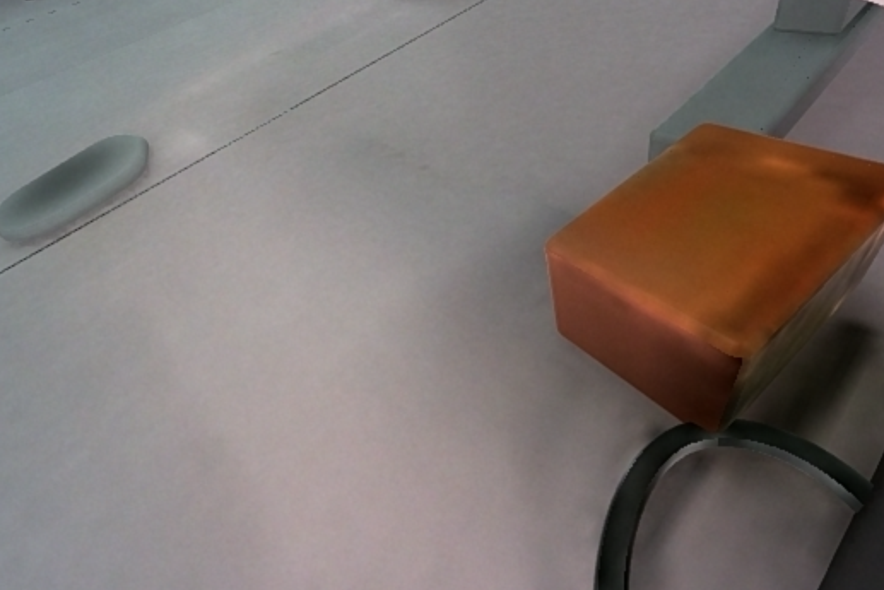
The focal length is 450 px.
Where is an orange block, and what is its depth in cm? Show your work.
Pixel: (732, 204)
Endpoints: (607, 369), (808, 145)
Size in pixels = sqrt((808 - 607)^2 + (369 - 145)^2) = 301 px
Actual size: about 14.1 cm
Depth = focal length * actual size / size in pixels = 450 * 14.1 / 301 = 21.1 cm
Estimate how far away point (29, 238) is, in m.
0.446
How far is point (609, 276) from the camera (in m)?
0.183
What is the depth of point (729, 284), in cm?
16.8
